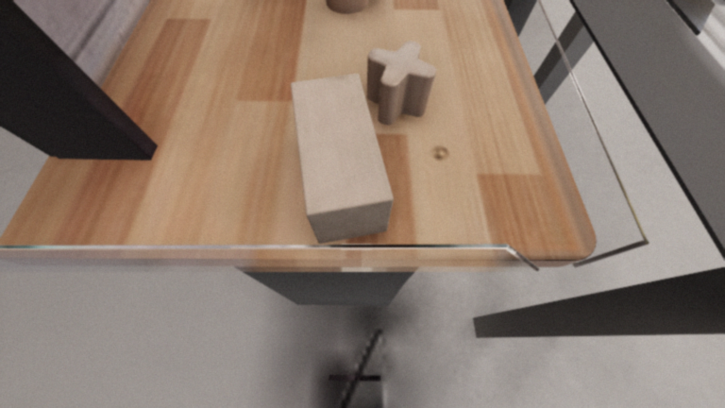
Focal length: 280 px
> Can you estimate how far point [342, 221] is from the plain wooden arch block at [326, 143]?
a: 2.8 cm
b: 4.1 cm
a
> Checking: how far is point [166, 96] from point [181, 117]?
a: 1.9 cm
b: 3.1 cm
a
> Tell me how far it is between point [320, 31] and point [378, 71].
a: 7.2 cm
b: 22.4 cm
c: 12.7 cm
a
